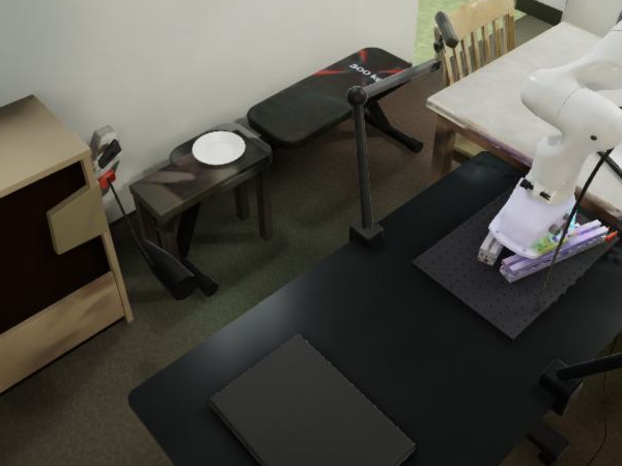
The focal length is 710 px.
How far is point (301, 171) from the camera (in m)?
3.125
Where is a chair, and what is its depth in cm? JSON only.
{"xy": [480, 11], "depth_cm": 250.7}
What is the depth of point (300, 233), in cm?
283.1
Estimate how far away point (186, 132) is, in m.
2.760
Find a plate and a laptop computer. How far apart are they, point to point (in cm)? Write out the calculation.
Plate: at (219, 149), depth ~ 254.9 cm
Laptop computer: at (344, 457), depth ~ 134.4 cm
Difference in the image plane ~ 71.6 cm
Depth difference = 254.9 - 134.4 = 120.5 cm
Distance = sqrt(difference in the image plane**2 + depth difference**2) = sqrt(71.6**2 + 120.5**2) = 140.2 cm
